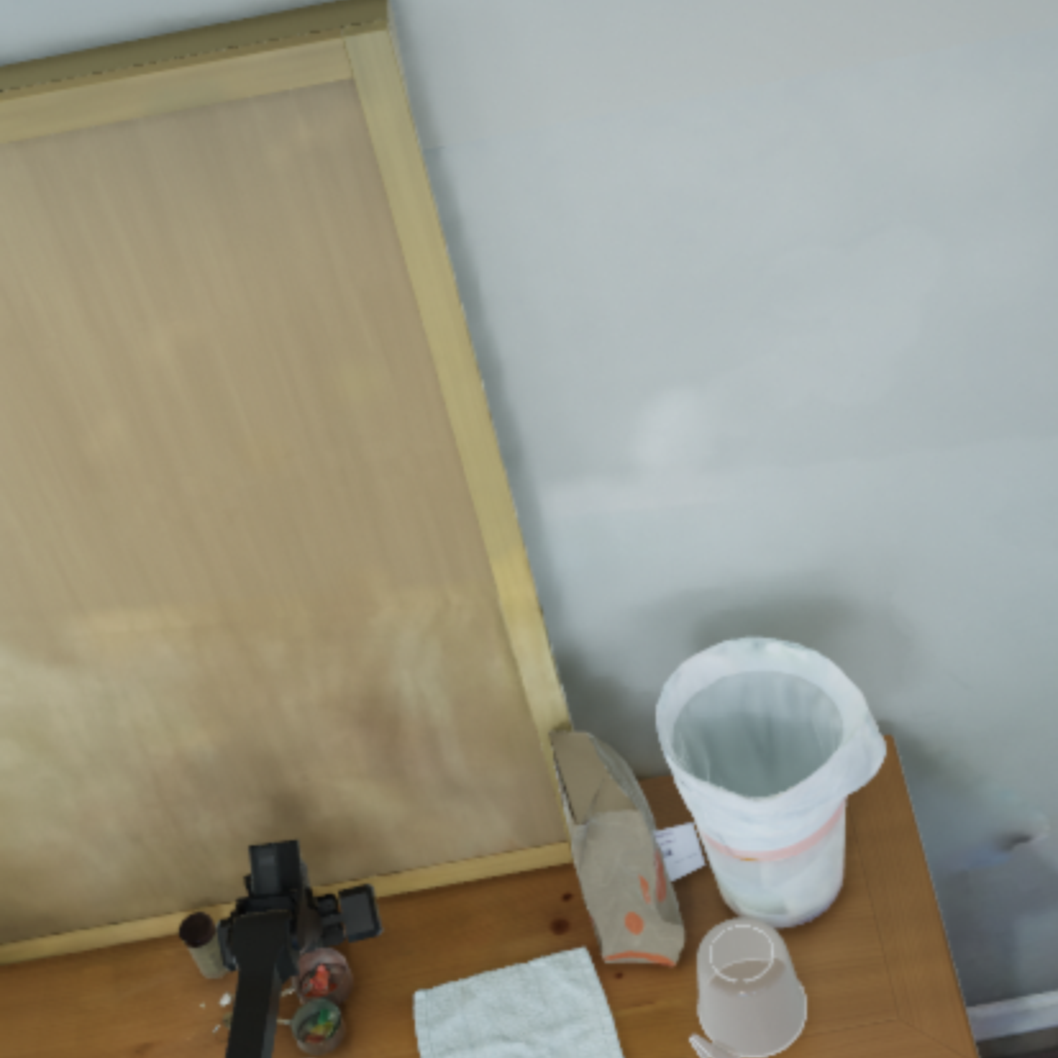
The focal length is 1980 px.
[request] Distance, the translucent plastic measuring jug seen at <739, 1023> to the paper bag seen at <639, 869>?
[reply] 0.21 m
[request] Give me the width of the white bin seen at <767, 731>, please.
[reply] 0.23 m
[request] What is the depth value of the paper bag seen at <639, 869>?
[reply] 2.30 m
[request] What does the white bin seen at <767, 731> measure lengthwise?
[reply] 0.35 m
